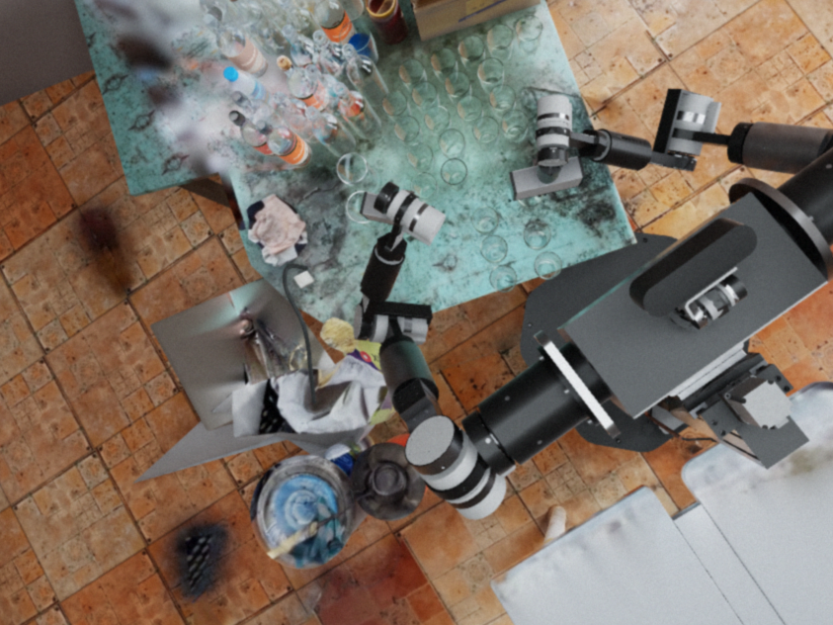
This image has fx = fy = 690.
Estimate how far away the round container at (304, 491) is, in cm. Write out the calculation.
True size ≈ 32.6 cm
Edges: (263, 549), (344, 471)
Size in the image = sqrt((344 - 263)^2 + (549 - 471)^2) = 112 px
Depth = focal length * true size / size in the image = 690 * 32.6 / 112 = 200.8 cm
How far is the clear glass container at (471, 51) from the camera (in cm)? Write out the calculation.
True size ≈ 9.8 cm
Edges: (471, 34), (471, 74)
Size in the image = 74 - 34 = 40 px
Depth = focal length * true size / size in the image = 690 * 9.8 / 40 = 169.1 cm
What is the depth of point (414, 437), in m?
1.14
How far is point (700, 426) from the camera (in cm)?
121.4
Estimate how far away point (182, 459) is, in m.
2.28
